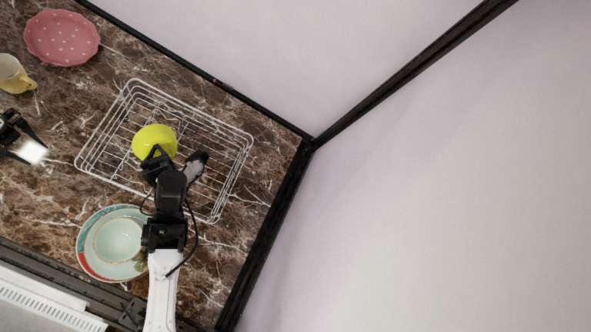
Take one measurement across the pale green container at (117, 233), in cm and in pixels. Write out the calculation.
Actual span ~ 12.0 cm
Edges: (117, 217), (117, 263)
Span in pixels = 263 - 217 = 46 px
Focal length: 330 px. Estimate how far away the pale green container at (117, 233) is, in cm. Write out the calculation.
Distance = focal length * actual span / span in pixels = 330 * 12.0 / 46 = 86.1 cm
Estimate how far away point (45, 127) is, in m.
0.958
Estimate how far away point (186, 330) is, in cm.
93.2
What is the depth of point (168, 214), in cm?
67.5
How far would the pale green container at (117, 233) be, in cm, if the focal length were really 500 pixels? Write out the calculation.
Distance = focal length * actual span / span in pixels = 500 * 12.0 / 46 = 130.4 cm
